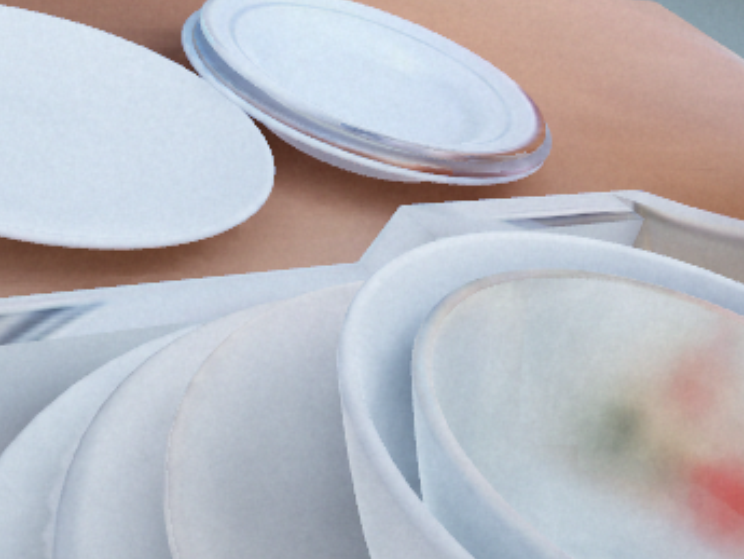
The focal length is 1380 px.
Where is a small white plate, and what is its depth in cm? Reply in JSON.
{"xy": [52, 173], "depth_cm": 44.1}
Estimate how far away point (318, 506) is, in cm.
26.8
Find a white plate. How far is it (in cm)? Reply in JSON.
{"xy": [397, 102], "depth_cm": 56.9}
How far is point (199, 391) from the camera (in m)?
0.250
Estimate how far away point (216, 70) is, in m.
0.509
